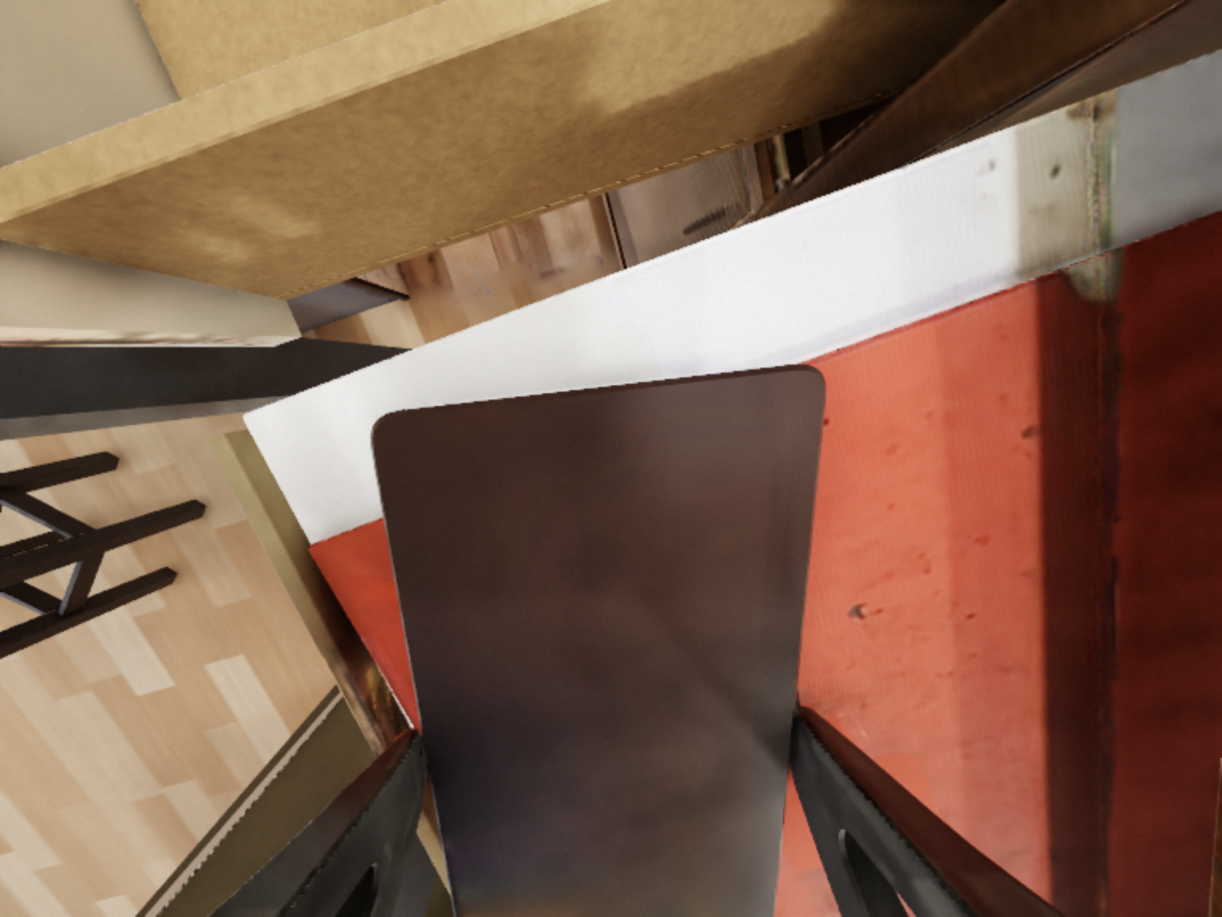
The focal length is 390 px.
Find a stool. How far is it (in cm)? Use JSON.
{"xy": [70, 542], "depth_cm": 65.9}
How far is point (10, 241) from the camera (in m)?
0.09
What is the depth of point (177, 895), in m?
0.53
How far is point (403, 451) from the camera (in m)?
0.07
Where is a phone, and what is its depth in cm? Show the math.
Position in the image: (605, 642)
Opposite edges: (406, 640), (801, 640)
Size in the image = 801 - 406 = 395 px
True size ≈ 7.6 cm
Distance from the camera = focal length × true size / size in the image = 390 × 7.6 / 395 = 7.5 cm
